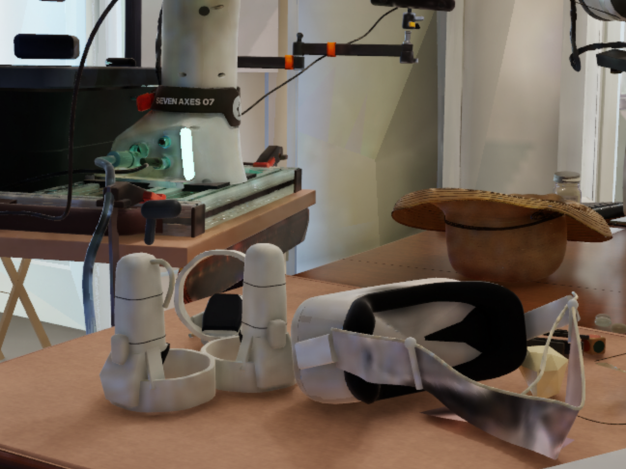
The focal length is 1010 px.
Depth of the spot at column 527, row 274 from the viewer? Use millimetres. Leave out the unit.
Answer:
1310
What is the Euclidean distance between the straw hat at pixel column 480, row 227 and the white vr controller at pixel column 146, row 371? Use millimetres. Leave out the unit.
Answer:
600
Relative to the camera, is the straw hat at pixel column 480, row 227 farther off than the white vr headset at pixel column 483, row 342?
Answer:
Yep.
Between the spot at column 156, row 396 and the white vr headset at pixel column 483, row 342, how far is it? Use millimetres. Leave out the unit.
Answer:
278
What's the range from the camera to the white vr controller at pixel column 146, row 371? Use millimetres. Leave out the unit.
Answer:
824
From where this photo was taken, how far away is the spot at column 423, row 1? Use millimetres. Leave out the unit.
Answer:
2011
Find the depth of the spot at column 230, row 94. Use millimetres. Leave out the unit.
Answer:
1445
